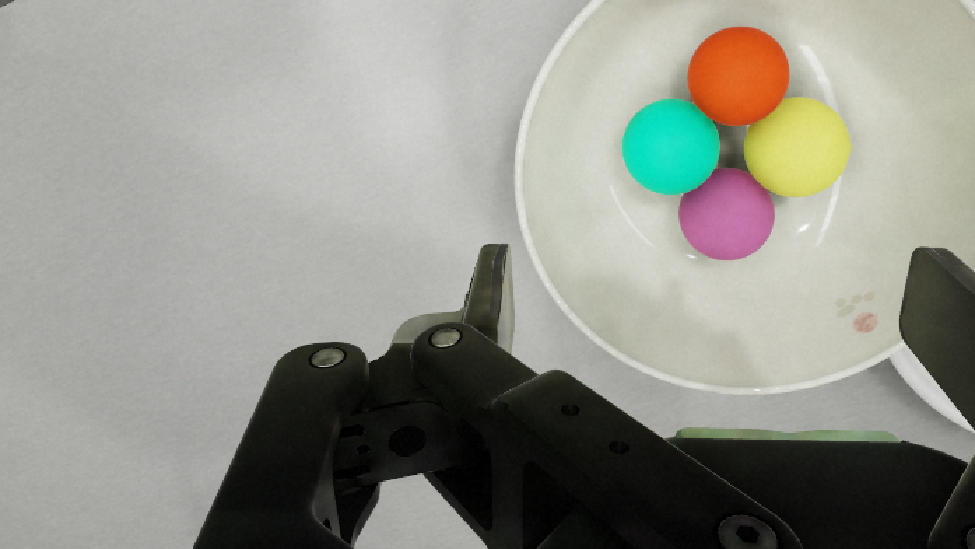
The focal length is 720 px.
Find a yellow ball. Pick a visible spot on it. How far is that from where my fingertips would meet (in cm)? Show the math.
Where the fingertips would meet: at (697, 257), depth ≈ 17.2 cm
Yellow ball: at (772, 151), depth ≈ 28.3 cm
Forward = object depth − fingertip depth = 28.3 − 17.2 = 11.1 cm
Right of the fingertips ≈ 5.5 cm
Down from the fingertips ≈ -3.1 cm
Straight-line distance = √(forward² + right² + down²) = √(11.1² + 5.5² + (-3.1)²) = 12.8 cm
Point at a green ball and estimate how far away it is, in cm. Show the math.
Location: (687, 139)
Opposite edges: (622, 146), (720, 146)
Size in the image = 720 − 622 = 98 px
True size ≈ 3.9 cm
Depth = focal length × true size ÷ size in the image = 720 × 3.9 ÷ 98 = 28.7 cm
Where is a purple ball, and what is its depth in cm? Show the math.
Location: (732, 221)
Opposite edges: (690, 244), (764, 187)
Size in the image = √((764 − 690)² + (244 − 187)²) = 93 px
True size ≈ 3.8 cm
Depth = focal length × true size ÷ size in the image = 720 × 3.8 ÷ 93 = 29.4 cm
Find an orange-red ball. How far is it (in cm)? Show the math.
Location: (736, 72)
Opposite edges: (702, 112), (774, 40)
Size in the image = √((774 − 702)² + (112 − 40)²) = 102 px
True size ≈ 3.8 cm
Depth = focal length × true size ÷ size in the image = 720 × 3.8 ÷ 102 = 26.8 cm
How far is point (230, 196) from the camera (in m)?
0.356
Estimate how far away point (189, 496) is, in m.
0.425
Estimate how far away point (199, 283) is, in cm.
37.5
